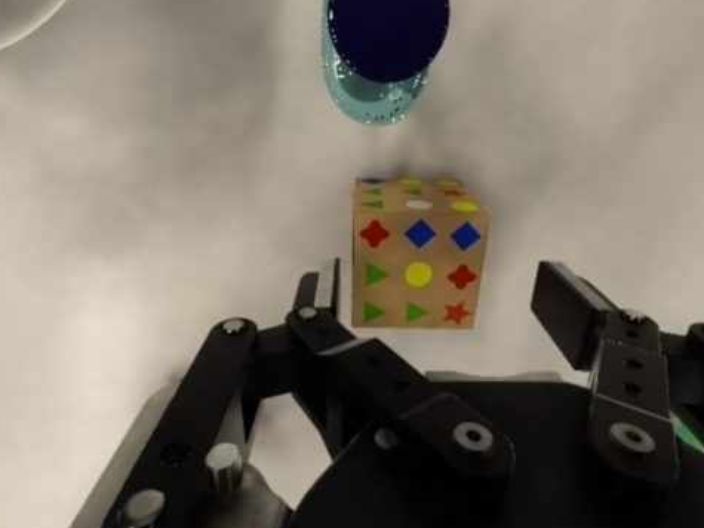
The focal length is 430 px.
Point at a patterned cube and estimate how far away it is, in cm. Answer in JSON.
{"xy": [442, 249], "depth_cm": 17.0}
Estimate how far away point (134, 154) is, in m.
0.206
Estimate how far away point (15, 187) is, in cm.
21.1
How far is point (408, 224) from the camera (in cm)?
16.5
